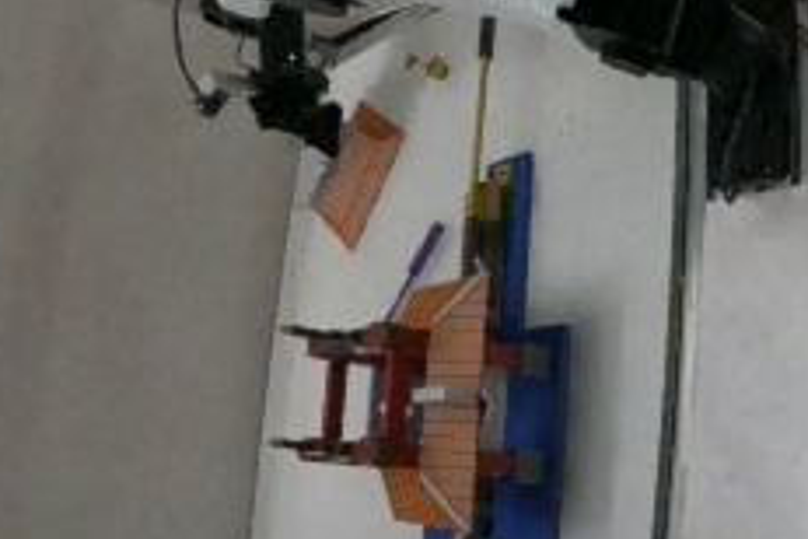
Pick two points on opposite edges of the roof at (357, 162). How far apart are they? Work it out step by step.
Physical size: about 15.9 cm
Edge pixels: (327, 223), (380, 116)
Size in the image = sqrt((380 - 327)^2 + (223 - 116)^2) = 119 px
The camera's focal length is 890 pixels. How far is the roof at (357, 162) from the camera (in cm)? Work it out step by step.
Distance from the camera = focal length * physical size / size in the image = 890 * 15.9 / 119 = 118.9 cm
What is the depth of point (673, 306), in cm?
71.1
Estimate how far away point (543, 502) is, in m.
0.759
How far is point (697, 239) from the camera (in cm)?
71.4
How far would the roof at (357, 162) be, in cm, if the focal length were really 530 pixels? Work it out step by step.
Distance from the camera = focal length * physical size / size in the image = 530 * 15.9 / 119 = 70.8 cm
